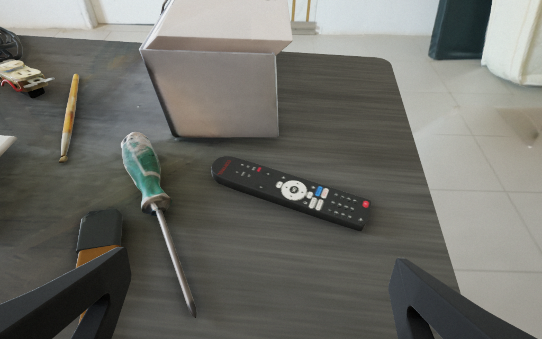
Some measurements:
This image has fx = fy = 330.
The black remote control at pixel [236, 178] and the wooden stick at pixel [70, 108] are 10.7 inches apart.
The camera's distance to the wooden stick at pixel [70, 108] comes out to 17.9 inches.
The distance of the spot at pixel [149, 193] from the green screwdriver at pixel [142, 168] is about 1.4 inches.
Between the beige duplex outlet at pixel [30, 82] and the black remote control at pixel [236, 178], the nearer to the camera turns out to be the black remote control.
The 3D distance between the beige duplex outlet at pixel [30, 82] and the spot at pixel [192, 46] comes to 10.9 inches.
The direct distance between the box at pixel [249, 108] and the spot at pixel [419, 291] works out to 12.8 inches.
